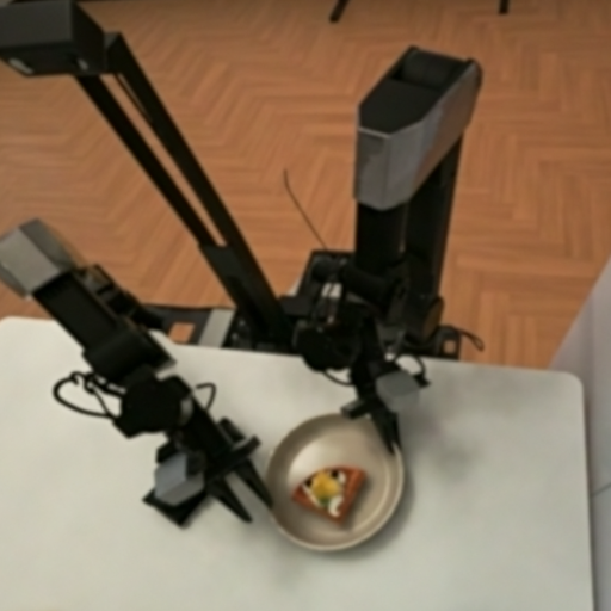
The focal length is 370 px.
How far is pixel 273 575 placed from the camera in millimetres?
439

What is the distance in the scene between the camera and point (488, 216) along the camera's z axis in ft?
6.13

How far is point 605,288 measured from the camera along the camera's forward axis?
0.57m

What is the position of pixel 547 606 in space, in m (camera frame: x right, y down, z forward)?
(0.301, 0.371, 0.312)

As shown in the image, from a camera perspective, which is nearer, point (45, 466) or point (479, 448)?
point (479, 448)

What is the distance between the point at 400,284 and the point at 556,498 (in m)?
0.37

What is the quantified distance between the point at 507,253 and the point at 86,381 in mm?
1715

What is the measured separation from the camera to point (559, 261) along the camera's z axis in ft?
5.13

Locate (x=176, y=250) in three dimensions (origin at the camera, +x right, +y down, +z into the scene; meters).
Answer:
(-0.600, -0.186, 2.270)

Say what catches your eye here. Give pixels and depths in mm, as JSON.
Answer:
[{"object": "triangular pastry", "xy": [316, 494], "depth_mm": 448}]

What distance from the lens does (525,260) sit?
1.62 metres

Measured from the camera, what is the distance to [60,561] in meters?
0.55

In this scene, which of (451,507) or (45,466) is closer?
(451,507)

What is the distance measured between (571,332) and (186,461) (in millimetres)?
765

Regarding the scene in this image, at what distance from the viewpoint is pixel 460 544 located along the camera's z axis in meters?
0.39

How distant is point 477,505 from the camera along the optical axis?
42.3 cm

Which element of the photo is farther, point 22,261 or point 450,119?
point 22,261

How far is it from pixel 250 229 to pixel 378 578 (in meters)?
1.99
